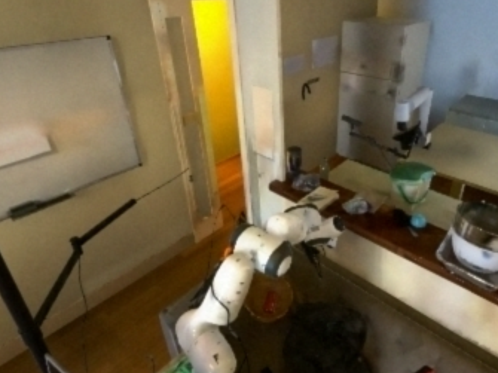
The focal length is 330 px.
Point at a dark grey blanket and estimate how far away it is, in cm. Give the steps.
Location: (320, 341)
Opposite edges: (282, 343), (364, 348)
Apparent span = sqrt((364 - 282)^2 + (348 - 343)^2) = 82 px
True span: about 39.7 cm
Depth = focal length * true span / apparent span = 330 * 39.7 / 82 = 159.8 cm
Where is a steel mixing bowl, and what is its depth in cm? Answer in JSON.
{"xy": [467, 225], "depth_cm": 126.6}
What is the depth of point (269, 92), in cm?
176.7
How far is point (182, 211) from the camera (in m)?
2.848
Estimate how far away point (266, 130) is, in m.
1.890
